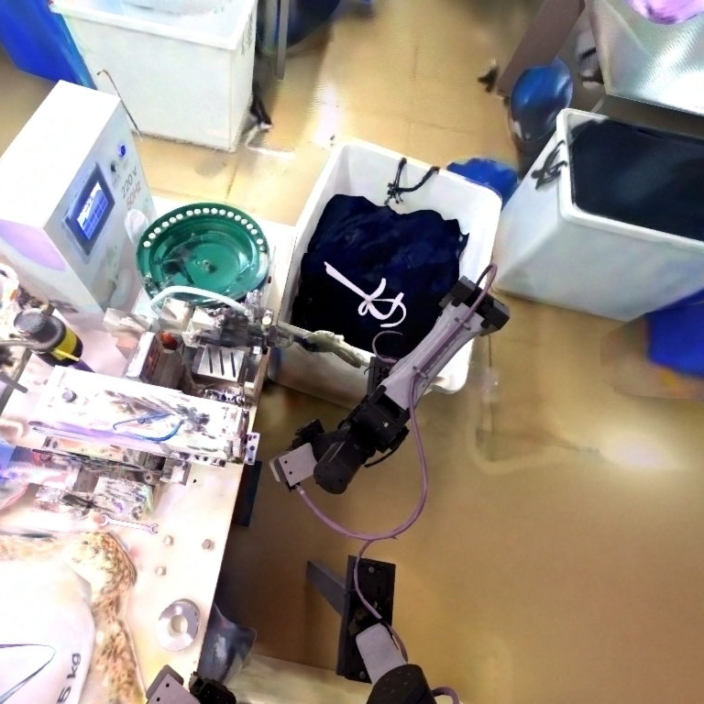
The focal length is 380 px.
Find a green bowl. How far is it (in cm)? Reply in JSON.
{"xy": [233, 273], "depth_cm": 89.0}
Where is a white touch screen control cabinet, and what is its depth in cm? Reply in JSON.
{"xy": [61, 192], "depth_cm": 65.1}
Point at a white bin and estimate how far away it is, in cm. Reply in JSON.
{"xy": [555, 265], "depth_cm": 180.7}
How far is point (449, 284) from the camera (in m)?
1.504
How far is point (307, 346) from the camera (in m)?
1.168
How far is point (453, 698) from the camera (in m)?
0.398
